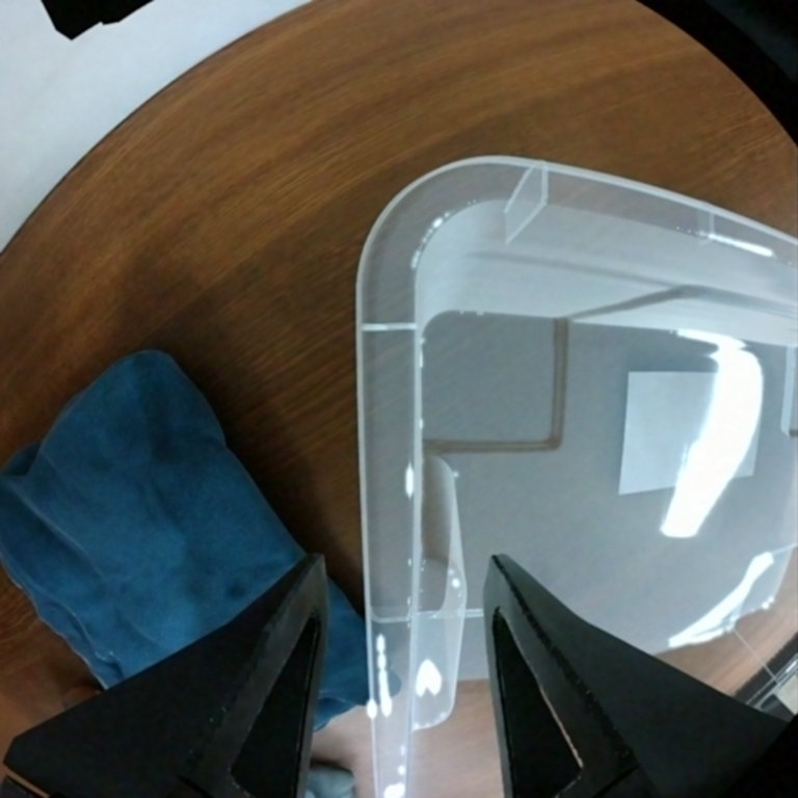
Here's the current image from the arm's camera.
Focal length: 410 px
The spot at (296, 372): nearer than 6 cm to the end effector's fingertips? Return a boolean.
False
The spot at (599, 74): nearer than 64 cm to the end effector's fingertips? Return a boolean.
True
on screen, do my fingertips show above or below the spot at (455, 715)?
Above
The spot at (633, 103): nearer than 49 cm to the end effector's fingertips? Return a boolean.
True
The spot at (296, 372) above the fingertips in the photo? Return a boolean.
True
